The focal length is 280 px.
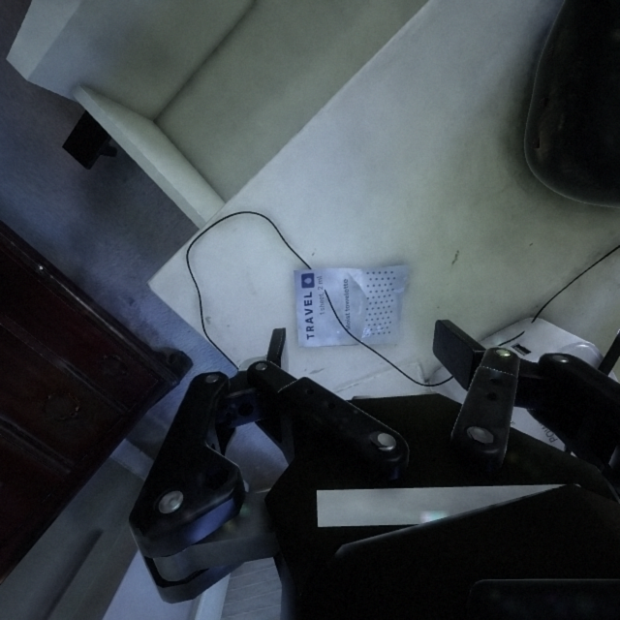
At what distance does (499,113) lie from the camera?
0.527 feet

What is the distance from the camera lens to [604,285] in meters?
0.198

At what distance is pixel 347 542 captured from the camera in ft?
0.177

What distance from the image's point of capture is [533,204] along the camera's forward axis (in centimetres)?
17.9

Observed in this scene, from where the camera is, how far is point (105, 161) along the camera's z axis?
30.63 inches

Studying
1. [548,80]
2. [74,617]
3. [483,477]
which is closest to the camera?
[483,477]

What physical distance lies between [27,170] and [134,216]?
30.2 cm

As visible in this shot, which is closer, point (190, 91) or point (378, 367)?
point (378, 367)

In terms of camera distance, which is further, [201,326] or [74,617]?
[74,617]

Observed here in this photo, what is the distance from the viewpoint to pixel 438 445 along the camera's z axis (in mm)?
75

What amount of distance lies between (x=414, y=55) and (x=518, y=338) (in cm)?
18.5

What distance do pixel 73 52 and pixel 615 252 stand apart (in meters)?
0.398

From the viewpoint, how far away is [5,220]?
83.5 cm

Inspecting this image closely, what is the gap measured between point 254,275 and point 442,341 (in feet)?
0.410

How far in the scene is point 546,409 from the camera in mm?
109

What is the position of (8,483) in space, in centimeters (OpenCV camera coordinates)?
(-51.7, 29.8, 47.6)

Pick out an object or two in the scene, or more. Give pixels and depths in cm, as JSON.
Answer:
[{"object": "dresser drawer", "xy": [68, 421], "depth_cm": 60.0}, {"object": "flat square packet", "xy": [359, 304], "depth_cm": 19.7}]

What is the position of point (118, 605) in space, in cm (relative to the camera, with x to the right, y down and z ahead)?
(-46.7, 72.2, 67.9)
